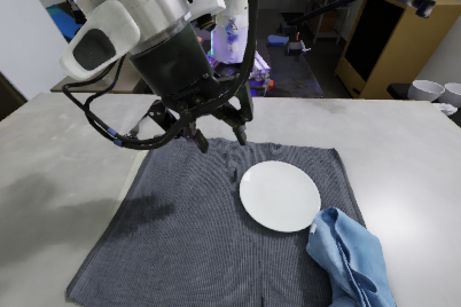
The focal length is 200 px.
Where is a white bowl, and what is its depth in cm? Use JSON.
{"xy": [458, 97], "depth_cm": 104.3}
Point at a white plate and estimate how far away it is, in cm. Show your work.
Pixel: (278, 198)
Endpoints: (239, 196), (319, 196)
Size in the image = 319 - 239 = 80 px
Actual size: about 13.9 cm
Distance = focal length * actual size / size in the image = 200 * 13.9 / 80 = 34.8 cm
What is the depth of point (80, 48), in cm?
15.2
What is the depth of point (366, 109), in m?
0.546
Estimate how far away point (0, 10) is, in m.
1.207
